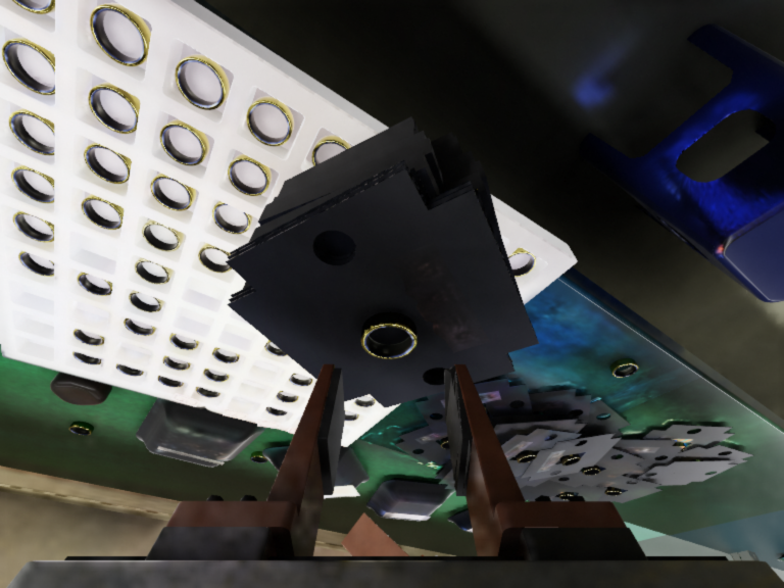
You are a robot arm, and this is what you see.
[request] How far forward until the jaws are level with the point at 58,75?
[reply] 8.4 cm.
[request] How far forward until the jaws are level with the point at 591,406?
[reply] 20.3 cm.
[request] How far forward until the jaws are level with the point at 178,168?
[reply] 9.8 cm.
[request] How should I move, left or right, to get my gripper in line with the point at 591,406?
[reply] From what I can see, right.
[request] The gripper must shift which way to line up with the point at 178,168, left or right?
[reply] Left, as far as I can tell.
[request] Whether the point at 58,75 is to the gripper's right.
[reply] no
